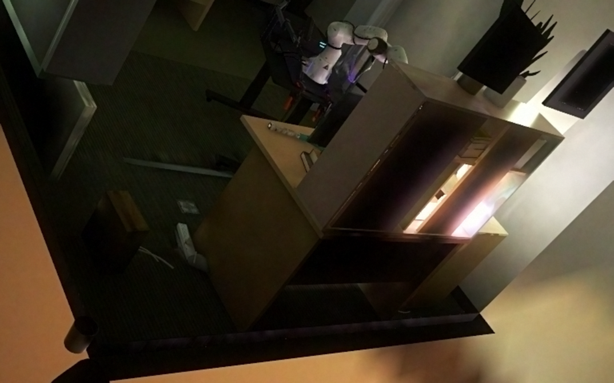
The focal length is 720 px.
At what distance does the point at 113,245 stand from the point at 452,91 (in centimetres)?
165.5

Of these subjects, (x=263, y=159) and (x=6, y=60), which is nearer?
(x=263, y=159)

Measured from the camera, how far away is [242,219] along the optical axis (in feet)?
11.785

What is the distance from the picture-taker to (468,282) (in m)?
5.037

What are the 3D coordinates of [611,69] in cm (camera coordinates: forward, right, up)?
(336.0, 142.2, 57.0)

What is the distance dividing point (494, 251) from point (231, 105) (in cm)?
213.8

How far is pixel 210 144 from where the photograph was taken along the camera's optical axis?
4.805 metres

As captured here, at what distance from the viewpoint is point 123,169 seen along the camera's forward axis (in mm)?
4043

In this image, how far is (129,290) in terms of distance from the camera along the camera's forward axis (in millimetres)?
3352

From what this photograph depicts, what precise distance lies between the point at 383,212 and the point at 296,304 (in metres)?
0.942

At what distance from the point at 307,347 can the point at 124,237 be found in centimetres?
117.0

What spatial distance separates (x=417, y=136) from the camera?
3.011 m

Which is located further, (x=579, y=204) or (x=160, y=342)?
(x=579, y=204)

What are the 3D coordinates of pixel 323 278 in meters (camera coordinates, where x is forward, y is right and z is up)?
(3.656, 0.083, -0.441)

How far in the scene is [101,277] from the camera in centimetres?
331.3

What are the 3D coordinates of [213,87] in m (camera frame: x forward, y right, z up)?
(5.488, -0.717, 0.797)

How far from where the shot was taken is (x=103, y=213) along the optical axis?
10.877ft

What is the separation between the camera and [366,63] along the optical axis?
4577mm

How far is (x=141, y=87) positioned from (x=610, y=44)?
2.984 meters

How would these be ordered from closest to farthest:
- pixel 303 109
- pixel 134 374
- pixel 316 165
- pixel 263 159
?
pixel 134 374, pixel 316 165, pixel 263 159, pixel 303 109

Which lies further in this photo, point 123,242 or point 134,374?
point 123,242

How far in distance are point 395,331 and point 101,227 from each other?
6.343 ft

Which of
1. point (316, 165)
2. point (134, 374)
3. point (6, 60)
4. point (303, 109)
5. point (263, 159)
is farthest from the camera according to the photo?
point (303, 109)
